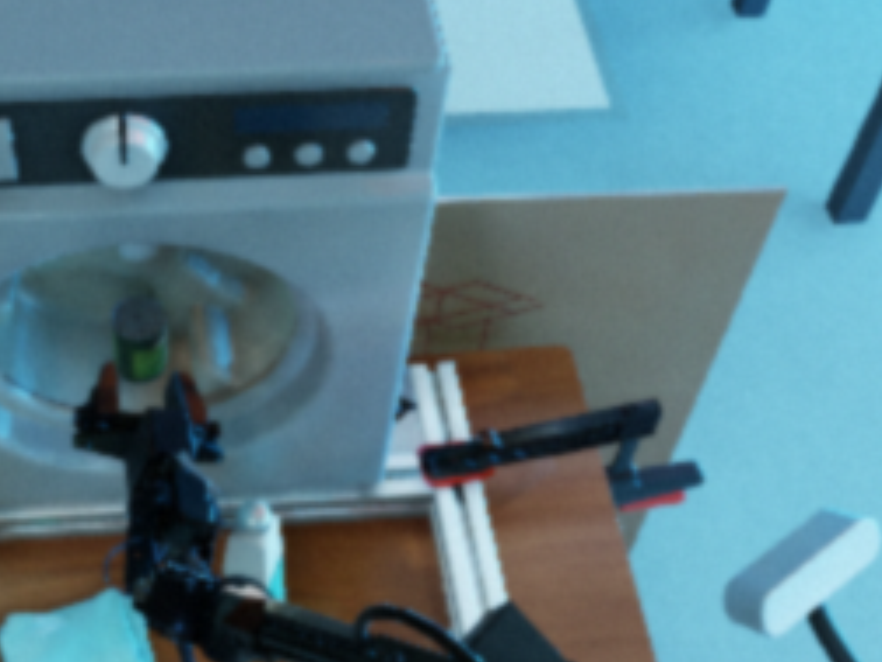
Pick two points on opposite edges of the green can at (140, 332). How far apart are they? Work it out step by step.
Actual size ~ 7.3 cm
Endpoints: (140, 295), (140, 385)
Apparent size = 385 - 295 = 90 px
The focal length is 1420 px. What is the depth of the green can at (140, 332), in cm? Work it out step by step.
Depth = focal length * actual size / apparent size = 1420 * 7.3 / 90 = 115.2 cm
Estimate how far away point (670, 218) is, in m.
1.23
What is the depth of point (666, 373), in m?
1.41
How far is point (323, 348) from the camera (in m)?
1.02
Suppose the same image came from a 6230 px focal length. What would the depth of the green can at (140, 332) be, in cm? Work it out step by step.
Depth = focal length * actual size / apparent size = 6230 * 7.3 / 90 = 505.3 cm
